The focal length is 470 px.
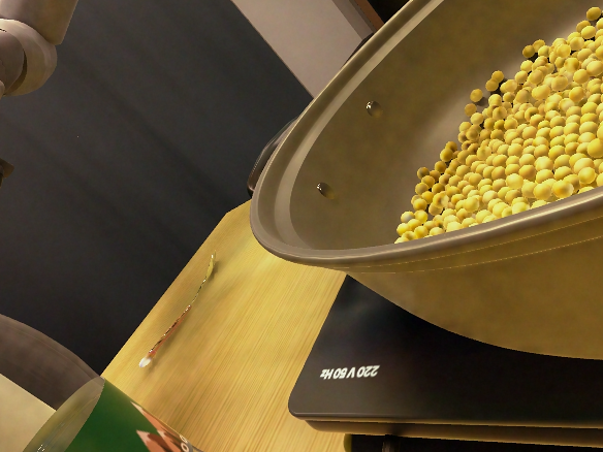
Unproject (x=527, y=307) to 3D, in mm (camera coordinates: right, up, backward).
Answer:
(43, -16, -89)

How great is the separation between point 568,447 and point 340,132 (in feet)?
0.555

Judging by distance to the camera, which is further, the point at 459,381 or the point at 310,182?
the point at 310,182

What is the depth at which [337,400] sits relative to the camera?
19.4 cm

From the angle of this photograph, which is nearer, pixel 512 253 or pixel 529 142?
pixel 512 253

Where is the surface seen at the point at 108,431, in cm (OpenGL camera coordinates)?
(-8.0, -8.6, -19.6)

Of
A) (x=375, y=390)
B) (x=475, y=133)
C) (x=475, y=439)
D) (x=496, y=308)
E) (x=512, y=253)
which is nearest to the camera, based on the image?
(x=512, y=253)

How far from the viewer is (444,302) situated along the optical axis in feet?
0.342

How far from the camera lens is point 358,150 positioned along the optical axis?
9.82 inches

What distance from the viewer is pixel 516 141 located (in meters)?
0.218

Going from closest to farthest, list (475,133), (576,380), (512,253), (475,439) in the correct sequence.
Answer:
1. (512,253)
2. (576,380)
3. (475,439)
4. (475,133)

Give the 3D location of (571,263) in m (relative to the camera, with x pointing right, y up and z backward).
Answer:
(0.043, -0.006, -0.073)

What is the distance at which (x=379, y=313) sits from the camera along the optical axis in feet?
0.716

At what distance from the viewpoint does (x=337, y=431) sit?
0.665 ft

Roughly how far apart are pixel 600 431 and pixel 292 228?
105 mm

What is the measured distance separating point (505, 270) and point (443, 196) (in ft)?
0.466

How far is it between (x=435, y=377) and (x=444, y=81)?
0.593 ft

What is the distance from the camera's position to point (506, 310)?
94 mm

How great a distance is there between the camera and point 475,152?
0.789 feet

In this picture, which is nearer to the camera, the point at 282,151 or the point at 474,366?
the point at 474,366

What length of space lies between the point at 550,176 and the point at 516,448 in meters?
0.102

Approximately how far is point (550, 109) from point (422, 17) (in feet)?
0.320

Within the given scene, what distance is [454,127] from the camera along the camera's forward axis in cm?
26.9
